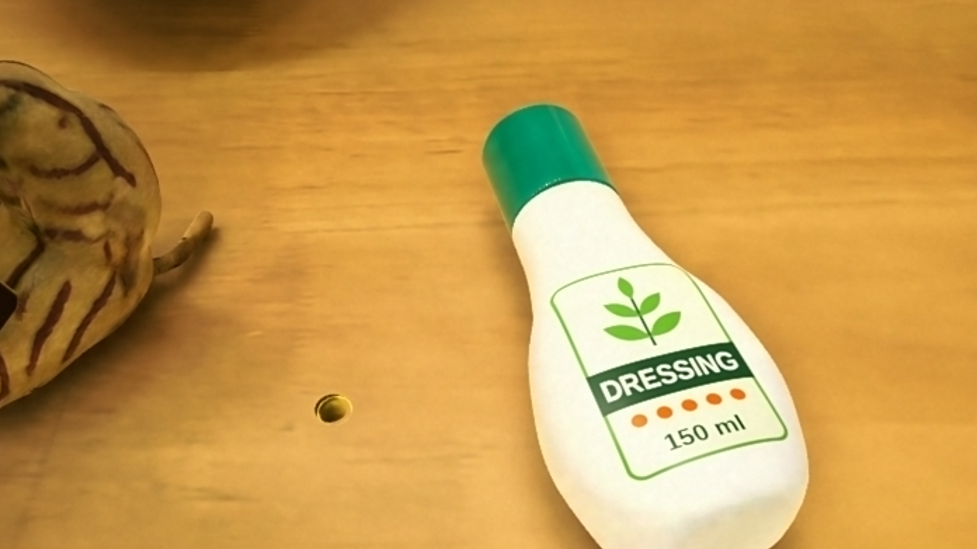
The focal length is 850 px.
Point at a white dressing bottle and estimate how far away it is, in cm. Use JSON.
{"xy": [626, 378], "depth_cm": 19.9}
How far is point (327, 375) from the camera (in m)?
0.253
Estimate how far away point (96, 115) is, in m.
0.209
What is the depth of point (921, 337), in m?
0.256
